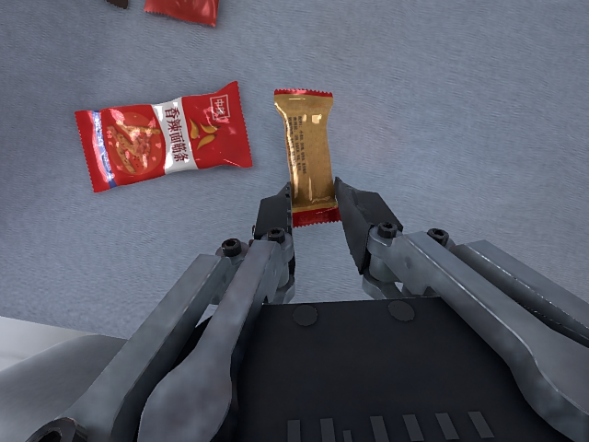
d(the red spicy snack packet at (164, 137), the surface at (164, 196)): 0.045 metres
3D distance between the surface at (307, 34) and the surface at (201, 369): 0.225 metres
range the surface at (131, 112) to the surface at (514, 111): 0.294 metres
